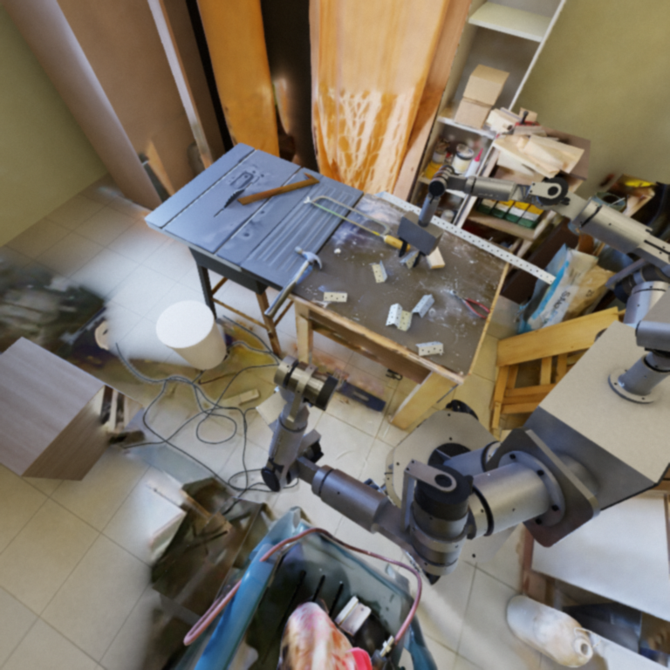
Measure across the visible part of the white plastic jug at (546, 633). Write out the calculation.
True size ≈ 17.2 cm
Edges: (537, 649), (561, 611)
Size in pixels = √((561 - 537)² + (649 - 611)²) = 45 px
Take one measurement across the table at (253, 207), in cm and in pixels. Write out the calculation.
True size ≈ 86.1 cm
Edges: (205, 300), (279, 157)
Size in pixels = √((279 - 205)² + (300 - 157)²) = 161 px
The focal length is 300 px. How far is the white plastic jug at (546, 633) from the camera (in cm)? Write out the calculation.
Depth = focal length · true size / size in pixels = 300 · 17.2 / 45 = 114.7 cm
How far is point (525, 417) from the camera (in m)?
1.779
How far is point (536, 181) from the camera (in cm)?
156.6
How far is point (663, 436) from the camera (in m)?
0.466
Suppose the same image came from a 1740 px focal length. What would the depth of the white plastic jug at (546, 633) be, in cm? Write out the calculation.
Depth = focal length · true size / size in pixels = 1740 · 17.2 / 45 = 665.1 cm
